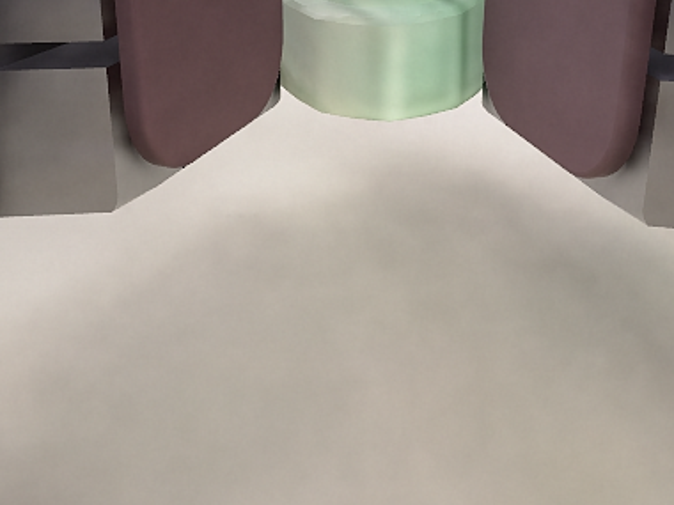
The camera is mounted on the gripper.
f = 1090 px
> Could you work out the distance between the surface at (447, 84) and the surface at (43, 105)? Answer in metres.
~0.054 m
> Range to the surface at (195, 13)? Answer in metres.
~0.112 m
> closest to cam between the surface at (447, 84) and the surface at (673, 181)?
The surface at (673, 181)
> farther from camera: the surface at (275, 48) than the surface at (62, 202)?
Yes
